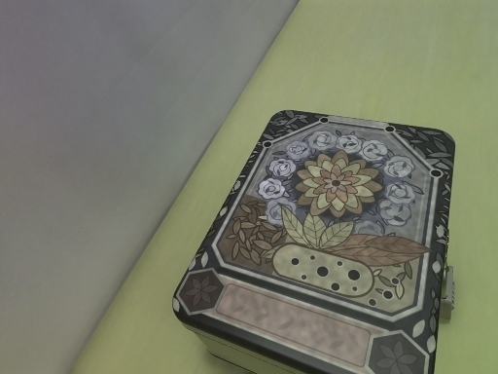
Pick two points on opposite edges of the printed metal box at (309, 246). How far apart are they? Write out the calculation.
True size: about 12.7 cm
Opposite edges: (207, 233), (446, 264)
Size in the image = sqrt((446 - 207)^2 + (264 - 233)^2) = 241 px
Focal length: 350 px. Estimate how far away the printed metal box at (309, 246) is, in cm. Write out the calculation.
Distance from the camera = focal length * true size / size in the image = 350 * 12.7 / 241 = 18.4 cm
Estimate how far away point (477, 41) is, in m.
0.404
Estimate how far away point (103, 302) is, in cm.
25.9
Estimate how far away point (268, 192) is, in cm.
22.1
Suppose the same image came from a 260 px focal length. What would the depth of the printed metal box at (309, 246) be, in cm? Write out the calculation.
Distance from the camera = focal length * true size / size in the image = 260 * 12.7 / 241 = 13.7 cm
